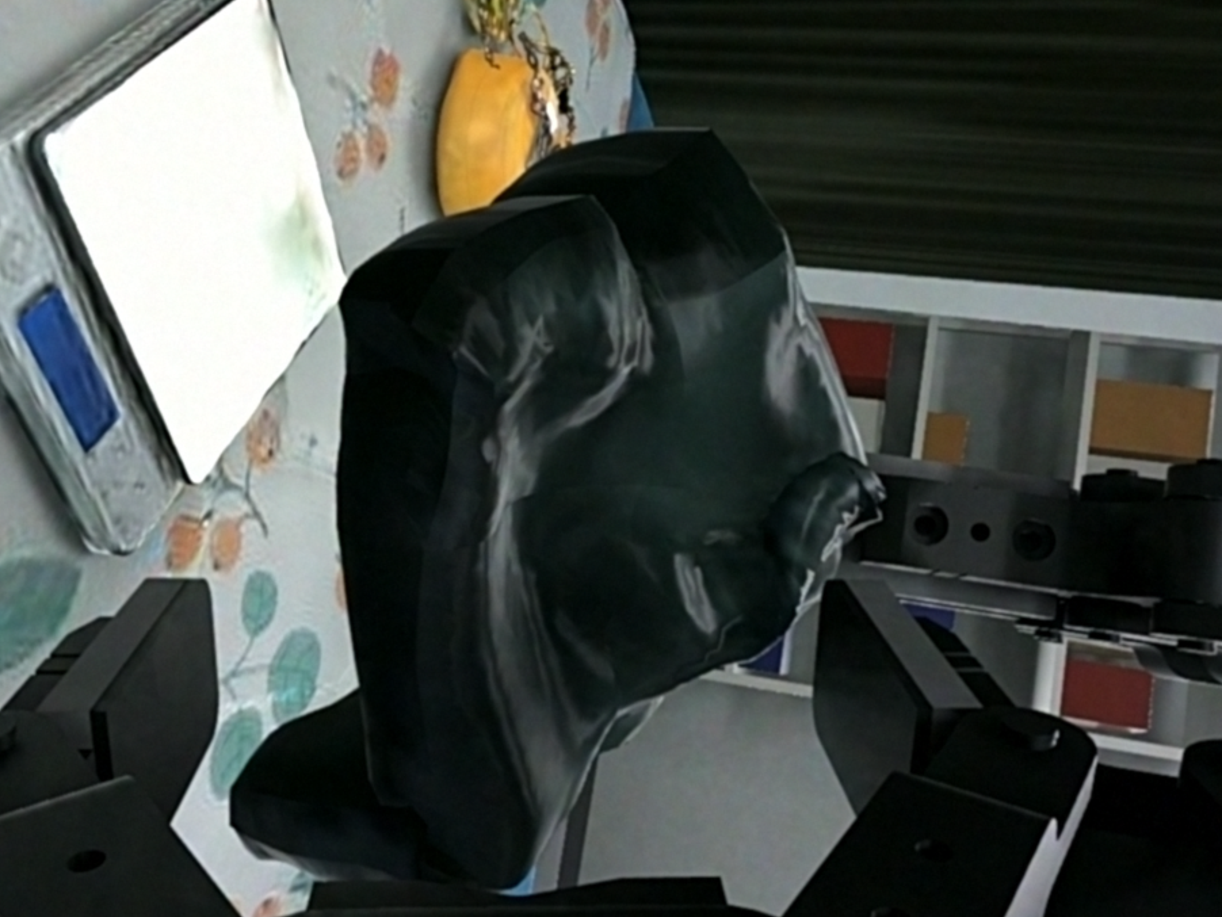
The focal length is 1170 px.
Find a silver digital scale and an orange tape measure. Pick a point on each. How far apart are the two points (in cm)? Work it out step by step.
Silver digital scale: at (197, 267), depth ≈ 29.4 cm
Orange tape measure: at (477, 117), depth ≈ 44.2 cm
Offset in the image plane ≈ 10.1 cm
Depth offset = 44.2 − 29.4 = 14.8 cm
Distance = √(offset in the image plane² + depth offset²) = √(10.1² + 14.8²) = 17.9 cm
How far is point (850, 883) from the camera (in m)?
0.078
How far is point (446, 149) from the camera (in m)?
0.447
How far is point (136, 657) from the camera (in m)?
0.121
